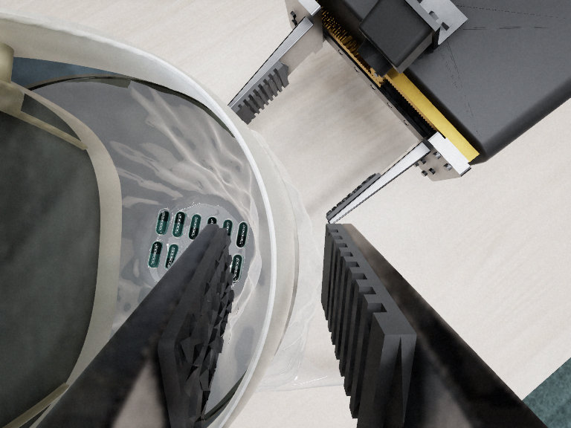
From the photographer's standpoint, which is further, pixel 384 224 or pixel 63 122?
pixel 384 224

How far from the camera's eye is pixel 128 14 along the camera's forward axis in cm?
24.2

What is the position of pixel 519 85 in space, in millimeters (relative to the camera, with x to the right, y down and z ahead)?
(107, -59, 120)

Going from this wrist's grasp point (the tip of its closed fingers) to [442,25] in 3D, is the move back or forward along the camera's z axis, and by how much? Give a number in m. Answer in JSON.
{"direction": "forward", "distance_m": 0.050}

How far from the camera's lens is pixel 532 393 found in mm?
840

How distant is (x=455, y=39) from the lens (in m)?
0.123

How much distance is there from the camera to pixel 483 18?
120 millimetres

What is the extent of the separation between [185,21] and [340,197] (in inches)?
8.58

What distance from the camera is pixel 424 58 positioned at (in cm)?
12.6

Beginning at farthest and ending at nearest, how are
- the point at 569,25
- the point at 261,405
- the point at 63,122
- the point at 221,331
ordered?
the point at 261,405 > the point at 569,25 > the point at 63,122 > the point at 221,331

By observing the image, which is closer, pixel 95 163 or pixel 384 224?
pixel 95 163

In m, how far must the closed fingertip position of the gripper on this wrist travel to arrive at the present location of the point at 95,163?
0.083

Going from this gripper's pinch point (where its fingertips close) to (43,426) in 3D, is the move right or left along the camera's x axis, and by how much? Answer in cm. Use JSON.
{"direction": "left", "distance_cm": 1.9}

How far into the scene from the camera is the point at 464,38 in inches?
4.82

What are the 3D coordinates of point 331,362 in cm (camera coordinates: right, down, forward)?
(3.8, 12.3, 21.5)

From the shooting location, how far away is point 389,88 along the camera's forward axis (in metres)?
0.156

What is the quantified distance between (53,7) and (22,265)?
0.299 metres

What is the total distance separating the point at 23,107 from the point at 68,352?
7.7 cm

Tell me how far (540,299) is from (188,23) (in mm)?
404

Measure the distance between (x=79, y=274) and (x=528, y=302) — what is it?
0.323 metres

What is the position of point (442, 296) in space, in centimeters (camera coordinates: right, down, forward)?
(13.5, 7.1, 22.6)

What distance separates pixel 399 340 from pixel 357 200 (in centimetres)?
11.7

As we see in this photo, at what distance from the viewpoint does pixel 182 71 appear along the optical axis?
0.212 feet

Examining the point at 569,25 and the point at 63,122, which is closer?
the point at 63,122

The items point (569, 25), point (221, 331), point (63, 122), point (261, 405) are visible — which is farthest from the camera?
point (261, 405)

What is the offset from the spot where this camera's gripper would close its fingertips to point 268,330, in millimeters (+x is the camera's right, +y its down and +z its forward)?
(-3, 13, -12)

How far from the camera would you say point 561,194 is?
0.242 m
